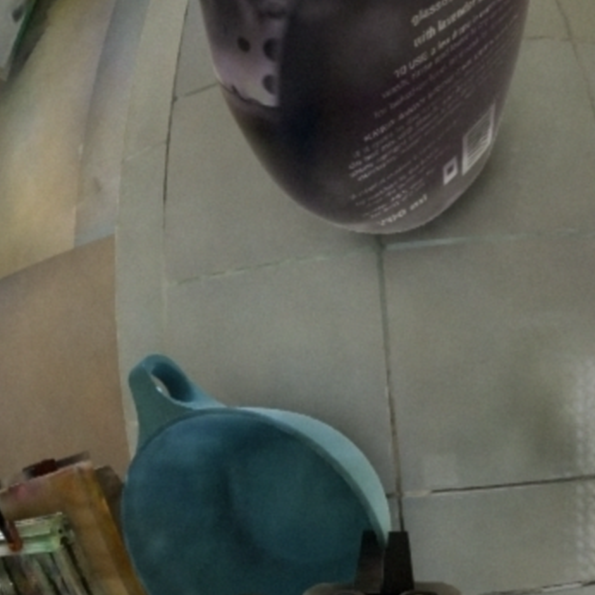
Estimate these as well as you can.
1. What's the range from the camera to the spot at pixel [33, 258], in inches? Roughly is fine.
62
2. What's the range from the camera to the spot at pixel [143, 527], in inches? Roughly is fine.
6
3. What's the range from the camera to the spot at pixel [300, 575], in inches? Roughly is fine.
6
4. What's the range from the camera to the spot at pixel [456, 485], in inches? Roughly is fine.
7
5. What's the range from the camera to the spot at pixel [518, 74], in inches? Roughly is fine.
7
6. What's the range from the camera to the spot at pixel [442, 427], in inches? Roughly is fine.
7
